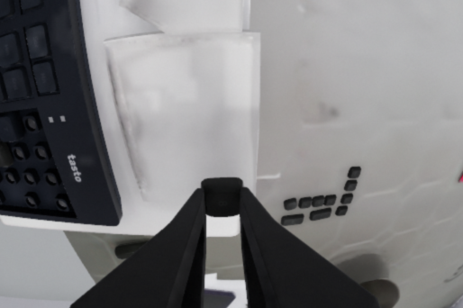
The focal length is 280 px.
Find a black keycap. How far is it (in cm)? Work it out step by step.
Position in the image: (218, 194)
Opposite edges: (222, 177), (222, 217)
Span in the image = 217 - 177 = 40 px
Actual span ~ 1.7 cm
Distance from the camera = focal length * actual span / span in the image = 280 * 1.7 / 40 = 11.9 cm
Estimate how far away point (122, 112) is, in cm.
13.2
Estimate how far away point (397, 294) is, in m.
0.52
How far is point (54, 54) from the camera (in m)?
0.10
